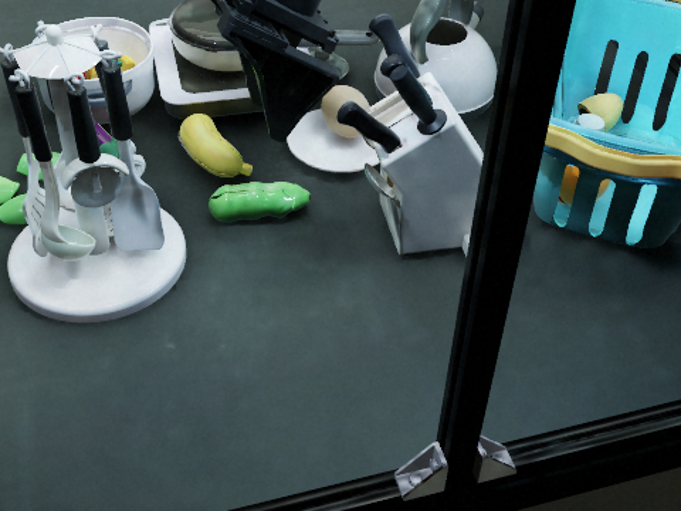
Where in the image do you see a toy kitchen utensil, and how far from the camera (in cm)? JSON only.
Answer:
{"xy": [94, 192], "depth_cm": 67.0}

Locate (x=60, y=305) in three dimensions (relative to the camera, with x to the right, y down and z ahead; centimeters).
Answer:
(-21.3, 3.8, 70.5)

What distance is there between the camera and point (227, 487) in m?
0.608

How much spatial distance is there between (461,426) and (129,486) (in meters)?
0.224

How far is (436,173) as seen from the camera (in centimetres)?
71.1

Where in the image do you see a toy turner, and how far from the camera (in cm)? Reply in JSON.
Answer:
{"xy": [134, 220], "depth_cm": 72.3}

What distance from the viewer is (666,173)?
2.191 ft

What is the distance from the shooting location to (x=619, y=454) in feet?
2.081

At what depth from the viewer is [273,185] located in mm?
798

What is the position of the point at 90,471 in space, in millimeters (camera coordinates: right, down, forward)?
(-166, 143, 614)

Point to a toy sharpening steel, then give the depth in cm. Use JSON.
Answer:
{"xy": [436, 122], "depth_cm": 68.2}

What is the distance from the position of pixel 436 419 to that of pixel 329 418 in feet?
0.247

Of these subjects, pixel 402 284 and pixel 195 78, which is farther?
pixel 195 78

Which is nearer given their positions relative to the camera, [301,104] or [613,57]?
[301,104]

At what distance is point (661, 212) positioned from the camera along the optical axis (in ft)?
2.412

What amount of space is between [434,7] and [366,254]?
25.3 centimetres

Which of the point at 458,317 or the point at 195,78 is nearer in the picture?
the point at 458,317

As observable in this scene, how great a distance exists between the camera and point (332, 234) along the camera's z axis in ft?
2.587

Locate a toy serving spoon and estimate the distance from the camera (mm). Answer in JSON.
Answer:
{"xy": [73, 240], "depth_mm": 723}

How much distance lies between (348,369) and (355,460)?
7.9 cm

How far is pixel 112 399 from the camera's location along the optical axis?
25.88 inches
